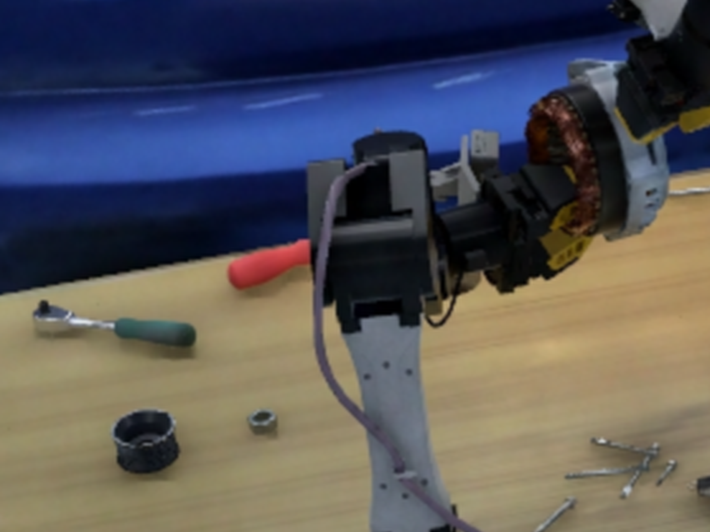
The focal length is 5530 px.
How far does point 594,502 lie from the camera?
180.20 inches

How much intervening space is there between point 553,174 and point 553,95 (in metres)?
0.067

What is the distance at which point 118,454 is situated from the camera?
4713 mm

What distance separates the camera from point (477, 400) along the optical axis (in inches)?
186.03

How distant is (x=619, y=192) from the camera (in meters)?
4.495

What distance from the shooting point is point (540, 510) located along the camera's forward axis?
4579 mm

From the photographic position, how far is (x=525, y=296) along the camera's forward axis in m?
4.849

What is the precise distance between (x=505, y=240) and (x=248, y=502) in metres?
0.328

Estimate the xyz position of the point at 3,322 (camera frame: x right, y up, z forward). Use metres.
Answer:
(-0.313, -0.050, 4.933)

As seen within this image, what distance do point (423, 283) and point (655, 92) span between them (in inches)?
13.01

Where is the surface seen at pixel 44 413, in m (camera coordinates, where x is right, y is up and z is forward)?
(-0.269, -0.128, 4.802)

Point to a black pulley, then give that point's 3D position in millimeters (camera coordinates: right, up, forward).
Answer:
(143, 431), at (-181, -141, 4733)

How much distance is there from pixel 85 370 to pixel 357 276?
0.713 metres

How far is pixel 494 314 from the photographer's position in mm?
4833

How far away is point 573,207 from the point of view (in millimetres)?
4553
